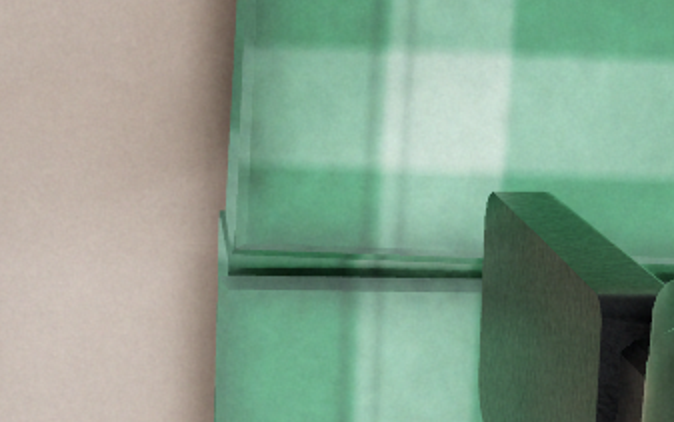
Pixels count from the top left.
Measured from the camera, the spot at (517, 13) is 6.2 inches away.
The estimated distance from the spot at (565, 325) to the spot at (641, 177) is 2.6 inches.
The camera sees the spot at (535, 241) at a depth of 4.3 inches.
